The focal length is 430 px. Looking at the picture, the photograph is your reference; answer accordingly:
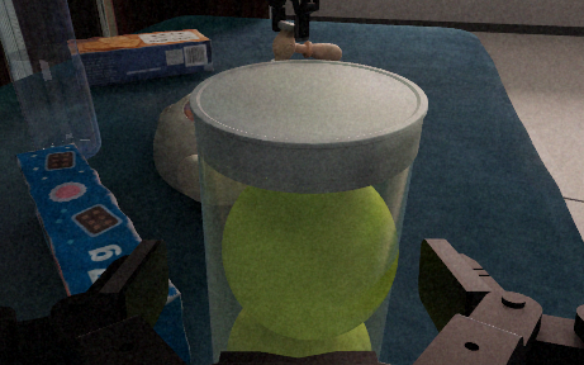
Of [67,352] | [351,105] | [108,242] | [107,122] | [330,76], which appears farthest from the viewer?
[107,122]

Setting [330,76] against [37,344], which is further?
[330,76]

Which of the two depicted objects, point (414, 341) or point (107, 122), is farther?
point (107, 122)

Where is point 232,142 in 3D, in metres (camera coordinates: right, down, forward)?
(-0.016, -0.011, 0.119)

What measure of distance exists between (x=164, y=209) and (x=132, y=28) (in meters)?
0.99

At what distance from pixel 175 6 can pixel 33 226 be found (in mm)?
939

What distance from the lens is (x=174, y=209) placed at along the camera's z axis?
1.209ft

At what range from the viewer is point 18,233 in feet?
1.12

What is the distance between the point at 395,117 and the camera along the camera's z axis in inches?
4.98

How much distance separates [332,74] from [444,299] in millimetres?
87

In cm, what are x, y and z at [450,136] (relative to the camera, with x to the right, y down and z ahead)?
(17.9, -5.3, 49.1)

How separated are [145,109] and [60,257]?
0.36 m

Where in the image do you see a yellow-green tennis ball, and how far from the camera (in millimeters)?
[370, 299], 148 millimeters

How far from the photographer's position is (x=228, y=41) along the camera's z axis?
0.87 m

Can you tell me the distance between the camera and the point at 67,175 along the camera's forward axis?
308 mm

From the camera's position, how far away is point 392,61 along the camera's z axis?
0.75 meters

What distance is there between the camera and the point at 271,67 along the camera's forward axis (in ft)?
0.55

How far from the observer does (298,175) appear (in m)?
0.12
